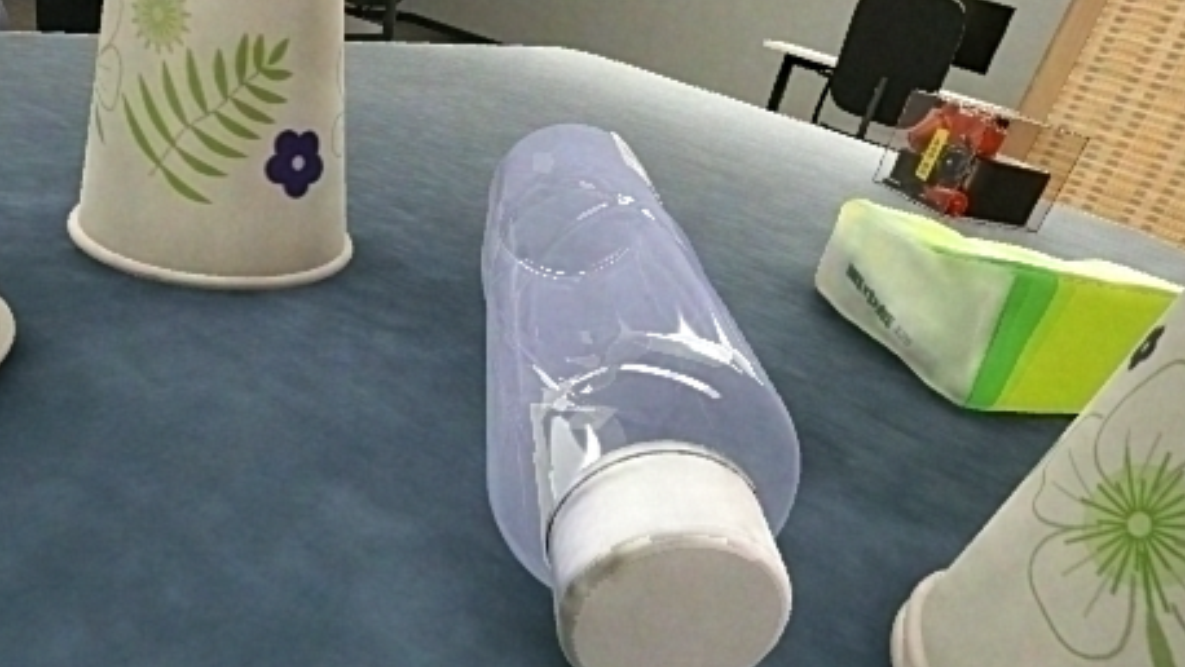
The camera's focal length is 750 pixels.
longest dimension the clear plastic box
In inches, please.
5.4
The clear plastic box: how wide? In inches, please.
3.3
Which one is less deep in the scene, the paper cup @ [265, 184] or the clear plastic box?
paper cup
